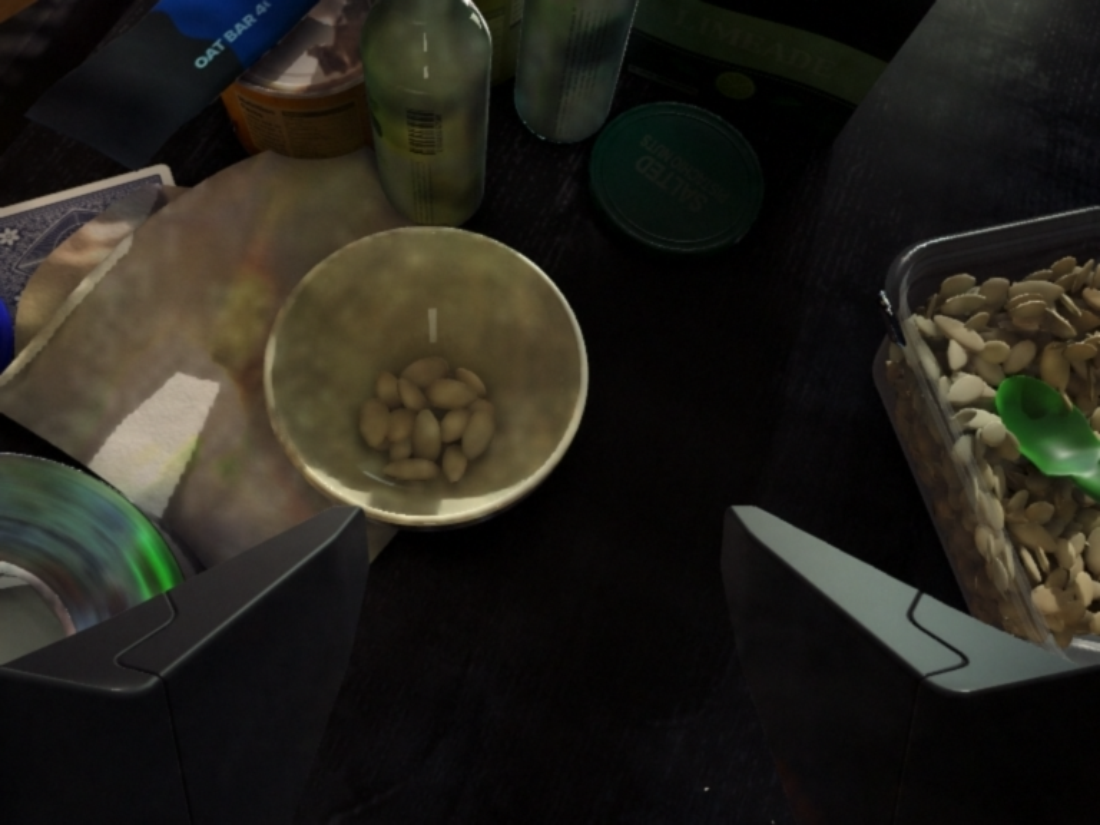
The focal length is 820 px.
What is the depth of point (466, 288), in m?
0.336
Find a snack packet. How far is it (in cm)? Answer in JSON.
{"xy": [143, 72], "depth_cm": 31.5}
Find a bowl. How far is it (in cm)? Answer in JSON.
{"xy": [502, 334], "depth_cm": 34.2}
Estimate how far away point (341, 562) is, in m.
0.103
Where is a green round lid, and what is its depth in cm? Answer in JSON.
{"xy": [688, 175], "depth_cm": 40.4}
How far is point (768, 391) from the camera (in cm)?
37.8
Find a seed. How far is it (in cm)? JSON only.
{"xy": [428, 437], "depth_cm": 33.9}
